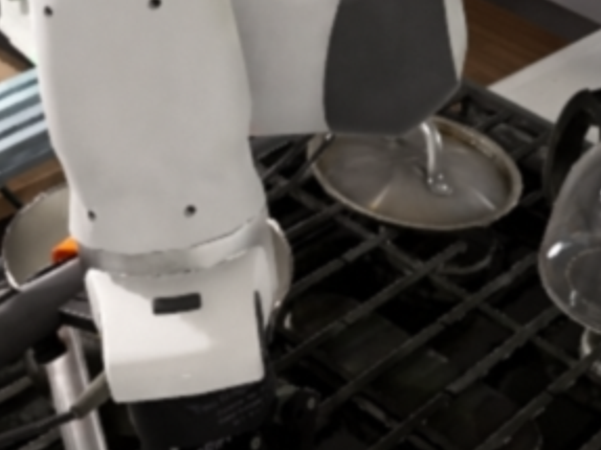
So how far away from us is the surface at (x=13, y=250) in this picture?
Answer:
The distance from the camera to the surface at (x=13, y=250) is 850 millimeters.
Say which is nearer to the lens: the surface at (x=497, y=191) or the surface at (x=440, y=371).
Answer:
Depth-wise, of the surface at (x=497, y=191) and the surface at (x=440, y=371), the nearer is the surface at (x=440, y=371).
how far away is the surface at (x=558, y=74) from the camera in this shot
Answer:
The photo places the surface at (x=558, y=74) at a depth of 1425 millimeters.
